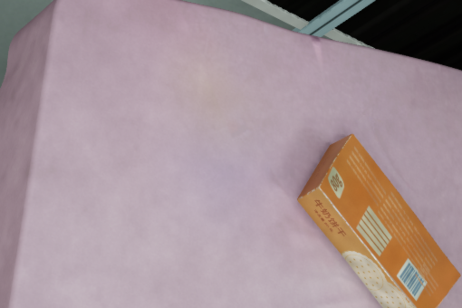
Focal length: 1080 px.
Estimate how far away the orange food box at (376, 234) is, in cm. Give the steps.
Real size ≈ 9.8 cm
Edges: (345, 259), (410, 208)
Size in pixels = √((410 - 345)² + (259 - 208)²) = 83 px
Depth = focal length · real size / size in pixels = 1080 · 9.8 / 83 = 127.5 cm
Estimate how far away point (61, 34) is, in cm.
115.6
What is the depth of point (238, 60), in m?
1.26
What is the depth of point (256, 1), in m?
1.98
